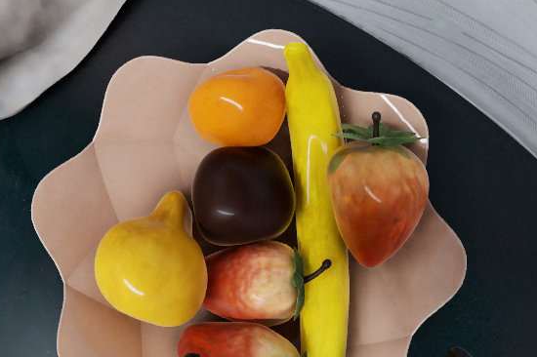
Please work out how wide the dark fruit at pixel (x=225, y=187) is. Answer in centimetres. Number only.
5.6
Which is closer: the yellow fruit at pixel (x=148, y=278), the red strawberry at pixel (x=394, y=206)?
yellow fruit
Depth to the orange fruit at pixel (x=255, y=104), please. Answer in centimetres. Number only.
16.5
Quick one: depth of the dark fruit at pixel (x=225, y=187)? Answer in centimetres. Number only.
16.6
